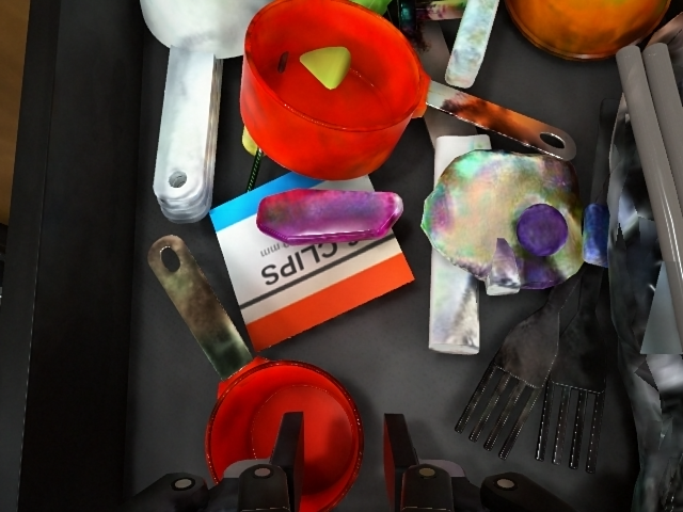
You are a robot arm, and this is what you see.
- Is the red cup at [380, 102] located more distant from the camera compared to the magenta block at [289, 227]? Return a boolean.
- true
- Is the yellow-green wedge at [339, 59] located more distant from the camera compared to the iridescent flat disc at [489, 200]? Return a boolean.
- true
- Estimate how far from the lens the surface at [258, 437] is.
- about 25.4 centimetres
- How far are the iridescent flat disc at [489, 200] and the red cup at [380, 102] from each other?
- about 7.5 centimetres
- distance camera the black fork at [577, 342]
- about 24.8 centimetres
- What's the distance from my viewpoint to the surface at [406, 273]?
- about 25.0 centimetres
